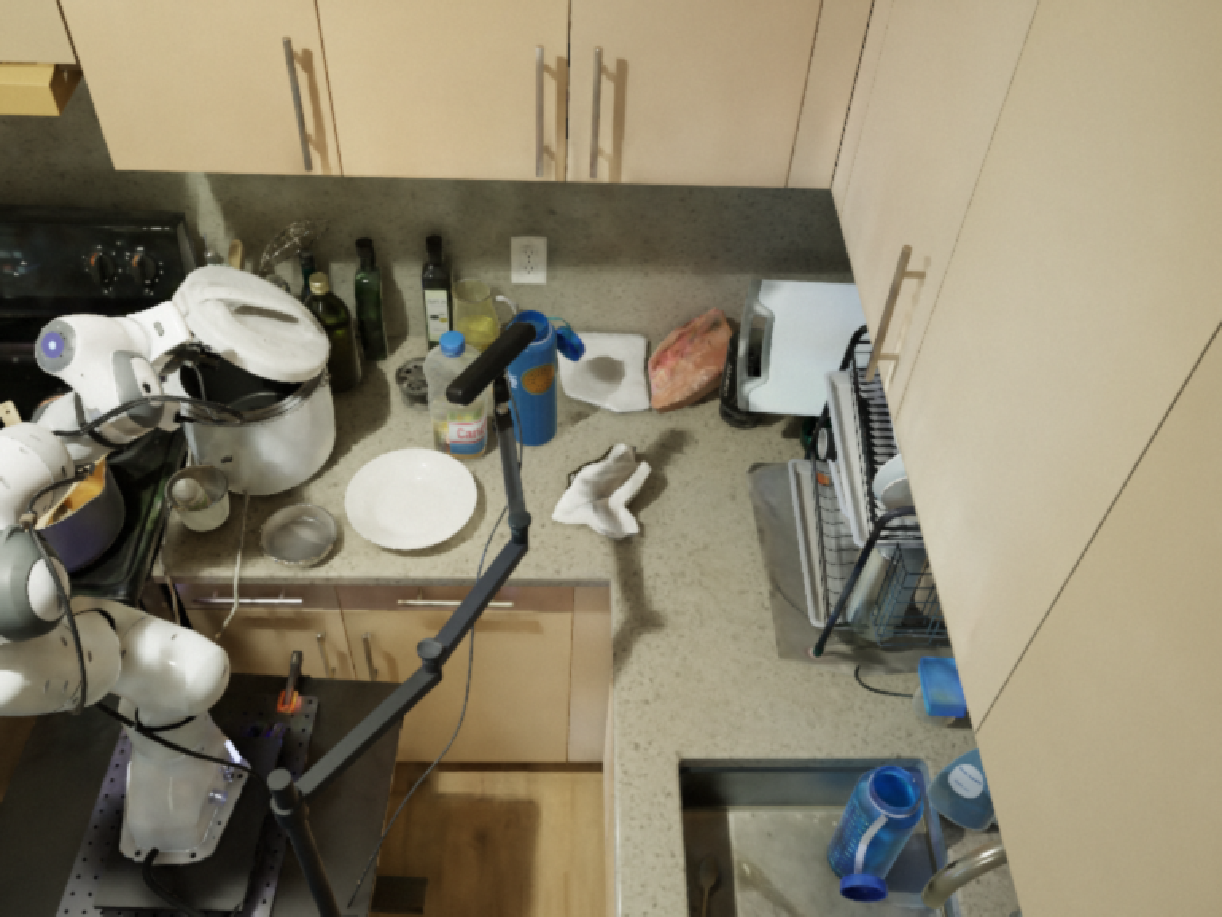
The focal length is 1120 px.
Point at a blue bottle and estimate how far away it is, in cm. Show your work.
Pixel: (872, 823)
Endpoints: (845, 897), (902, 769)
Size in the image = √((902 − 845)² + (897 − 769)²) = 140 px
Real size ≈ 20.5 cm
Depth = focal length × real size / size in the image = 1120 × 20.5 / 140 = 164.0 cm
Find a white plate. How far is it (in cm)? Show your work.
Pixel: (435, 497)
Endpoints: (345, 499), (476, 499)
Size in the image = 476 − 345 = 131 px
Real size ≈ 23.1 cm
Depth = focal length × real size / size in the image = 1120 × 23.1 / 131 = 197.5 cm
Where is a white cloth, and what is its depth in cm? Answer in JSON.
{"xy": [597, 486], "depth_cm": 202.3}
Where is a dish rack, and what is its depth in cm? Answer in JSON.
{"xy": [856, 437], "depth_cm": 176.9}
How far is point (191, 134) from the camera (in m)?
1.639
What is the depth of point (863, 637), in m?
1.828
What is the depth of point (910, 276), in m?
1.284
